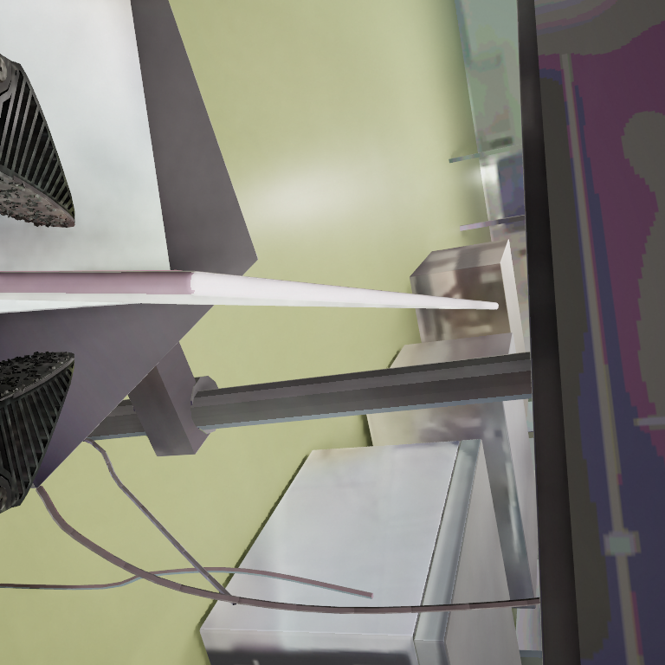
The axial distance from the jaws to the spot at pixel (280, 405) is 35.4cm.
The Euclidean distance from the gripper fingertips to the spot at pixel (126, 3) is 42.6cm.
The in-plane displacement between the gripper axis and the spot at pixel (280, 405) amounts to 1.3cm to the right and 8.8cm down.
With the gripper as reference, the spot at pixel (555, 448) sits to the right.
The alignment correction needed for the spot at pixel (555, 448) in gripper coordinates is 17.1cm to the right and 6.9cm down.
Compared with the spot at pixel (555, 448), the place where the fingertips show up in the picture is higher.
